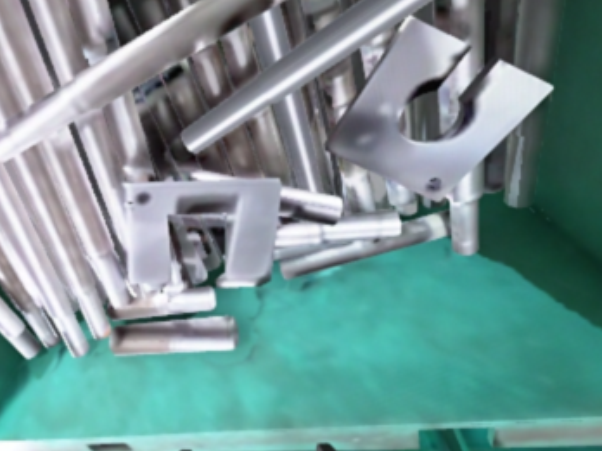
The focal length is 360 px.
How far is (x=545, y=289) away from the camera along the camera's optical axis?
17.0 centimetres

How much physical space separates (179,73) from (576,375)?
0.532ft

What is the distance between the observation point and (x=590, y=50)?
14.7cm

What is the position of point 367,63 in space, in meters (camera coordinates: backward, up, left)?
(-0.132, 0.057, -0.019)

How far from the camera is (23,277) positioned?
138 millimetres

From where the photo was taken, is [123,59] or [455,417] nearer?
[123,59]

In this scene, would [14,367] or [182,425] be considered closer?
[182,425]

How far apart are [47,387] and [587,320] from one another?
230 mm

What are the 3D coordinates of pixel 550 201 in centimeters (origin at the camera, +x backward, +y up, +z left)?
(-19.1, 1.2, -9.9)

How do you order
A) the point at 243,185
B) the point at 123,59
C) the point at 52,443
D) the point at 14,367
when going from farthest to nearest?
the point at 14,367
the point at 52,443
the point at 243,185
the point at 123,59

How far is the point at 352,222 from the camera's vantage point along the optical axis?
0.152 meters

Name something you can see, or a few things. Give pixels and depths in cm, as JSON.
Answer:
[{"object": "metal cylinder", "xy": [291, 204], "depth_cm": 13.9}, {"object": "shaft", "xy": [57, 228], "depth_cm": 11.9}, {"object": "silver slotted metal plate", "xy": [481, 109], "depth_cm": 13.0}, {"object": "grey metal plate", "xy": [260, 225], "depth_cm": 13.5}]

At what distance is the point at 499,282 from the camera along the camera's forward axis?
17.5 centimetres

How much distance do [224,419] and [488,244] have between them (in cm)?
13.9

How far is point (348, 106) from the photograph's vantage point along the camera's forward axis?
13.0 cm

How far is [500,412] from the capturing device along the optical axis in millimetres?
138

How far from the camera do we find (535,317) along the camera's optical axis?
162 mm
